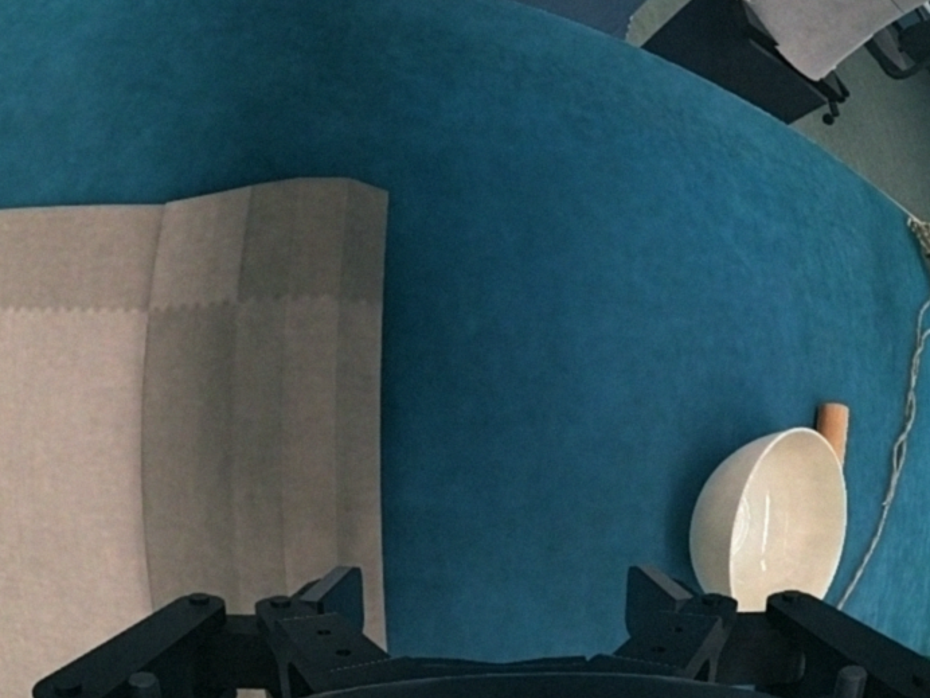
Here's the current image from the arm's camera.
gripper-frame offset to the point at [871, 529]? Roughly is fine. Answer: right 36 cm, down 5 cm, forward 23 cm
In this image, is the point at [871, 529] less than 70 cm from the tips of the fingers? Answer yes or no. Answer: yes
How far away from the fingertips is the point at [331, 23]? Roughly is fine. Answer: approximately 29 cm
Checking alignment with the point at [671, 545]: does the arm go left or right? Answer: right
